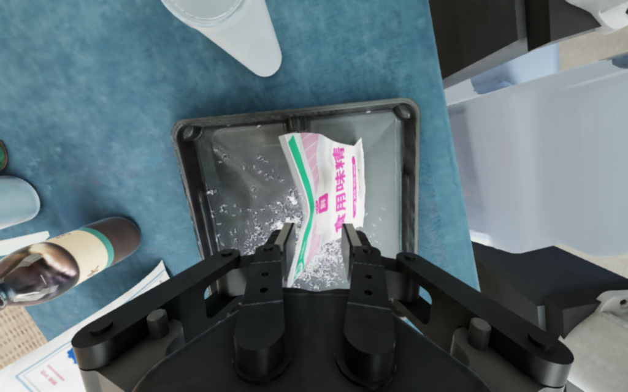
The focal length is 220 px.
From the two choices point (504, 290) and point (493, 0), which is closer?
point (493, 0)

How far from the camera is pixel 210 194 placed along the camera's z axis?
0.30 m

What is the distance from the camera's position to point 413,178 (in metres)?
0.26

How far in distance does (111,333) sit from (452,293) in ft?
0.35

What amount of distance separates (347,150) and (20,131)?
432mm

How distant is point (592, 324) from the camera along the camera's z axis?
0.29 m

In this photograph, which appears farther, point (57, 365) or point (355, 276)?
point (57, 365)

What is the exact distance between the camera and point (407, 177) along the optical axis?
0.886 ft

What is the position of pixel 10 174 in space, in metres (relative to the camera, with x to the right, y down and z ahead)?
(-0.423, -0.030, 0.312)

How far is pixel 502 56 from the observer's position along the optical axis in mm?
343

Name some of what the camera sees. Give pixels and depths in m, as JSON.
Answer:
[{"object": "dark bottle", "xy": [61, 267], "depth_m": 0.224}]

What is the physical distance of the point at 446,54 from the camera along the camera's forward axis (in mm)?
381

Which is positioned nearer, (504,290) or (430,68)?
(430,68)

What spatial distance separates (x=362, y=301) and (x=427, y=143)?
266 millimetres

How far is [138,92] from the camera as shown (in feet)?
0.92

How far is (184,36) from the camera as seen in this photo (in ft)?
0.86

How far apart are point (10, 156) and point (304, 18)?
43.2cm

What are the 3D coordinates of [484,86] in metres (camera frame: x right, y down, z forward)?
(0.488, -0.316, 0.643)
